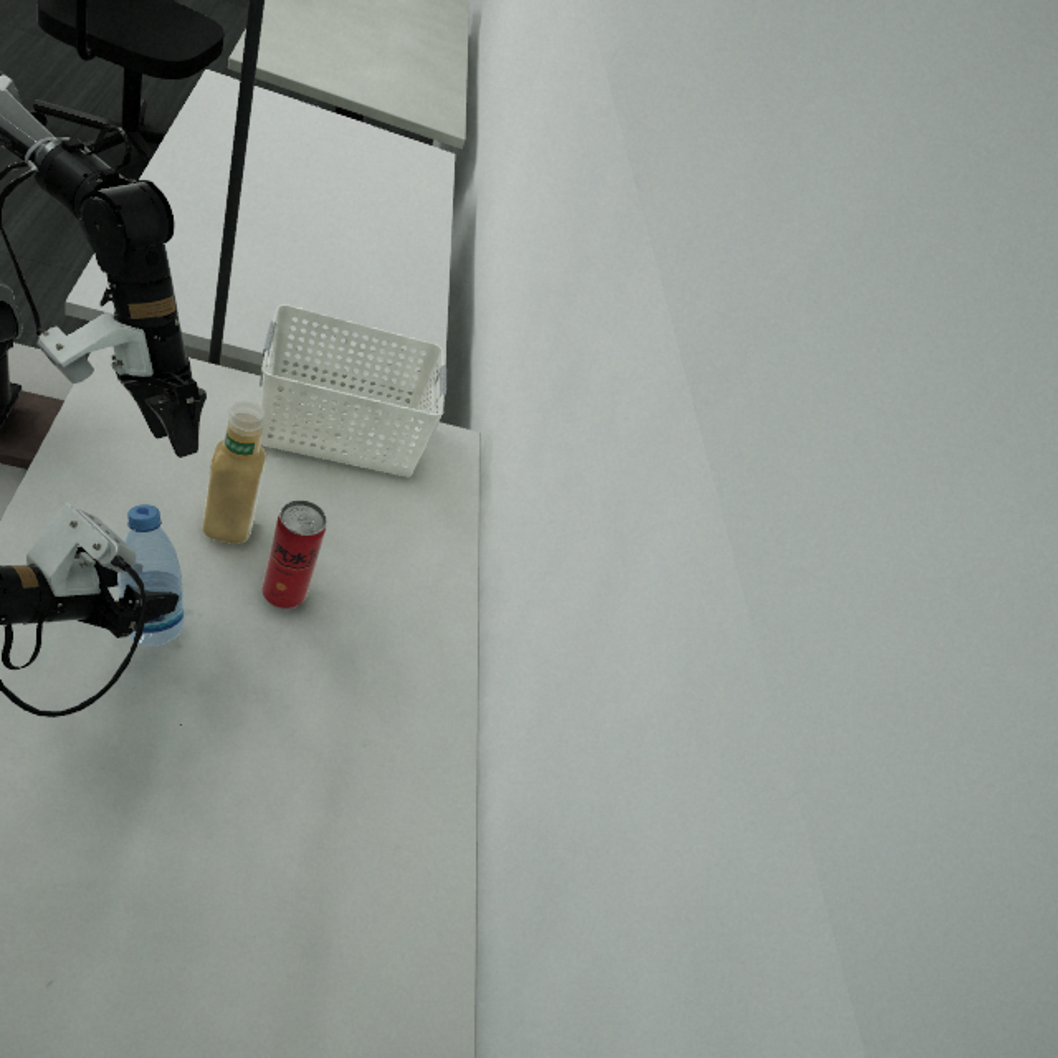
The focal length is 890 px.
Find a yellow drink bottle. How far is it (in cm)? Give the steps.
Pixel: (235, 505)
Edge pixels: (208, 476), (260, 487)
Size in the image = sqrt((260 - 208)^2 + (487 - 476)^2) = 53 px
Physical size ≈ 6.2 cm
Depth = focal length * physical size / size in the image = 890 * 6.2 / 53 = 104.1 cm
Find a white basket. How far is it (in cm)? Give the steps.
Pixel: (349, 417)
Edge pixels: (261, 372), (443, 412)
Size in the image = sqrt((443 - 261)^2 + (412 - 372)^2) = 186 px
Physical size ≈ 25.9 cm
Depth = focal length * physical size / size in the image = 890 * 25.9 / 186 = 123.9 cm
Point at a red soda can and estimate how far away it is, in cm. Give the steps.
Pixel: (295, 581)
Edge pixels: (271, 548), (317, 562)
Size in the image = sqrt((317 - 271)^2 + (562 - 548)^2) = 48 px
Physical size ≈ 5.6 cm
Depth = focal length * physical size / size in the image = 890 * 5.6 / 48 = 103.8 cm
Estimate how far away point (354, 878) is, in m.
0.927
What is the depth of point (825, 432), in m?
0.522
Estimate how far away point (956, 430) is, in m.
0.419
